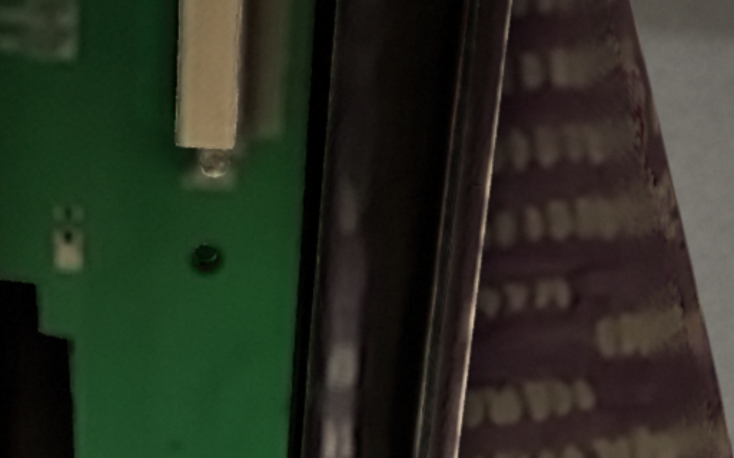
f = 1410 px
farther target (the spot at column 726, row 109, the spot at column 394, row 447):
spot at column 726, row 109
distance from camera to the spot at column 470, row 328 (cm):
10
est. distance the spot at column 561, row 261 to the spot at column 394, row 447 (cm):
2
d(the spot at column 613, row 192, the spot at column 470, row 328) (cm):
2
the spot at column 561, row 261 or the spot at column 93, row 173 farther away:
spot at column 561, row 261
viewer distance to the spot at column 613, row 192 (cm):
11
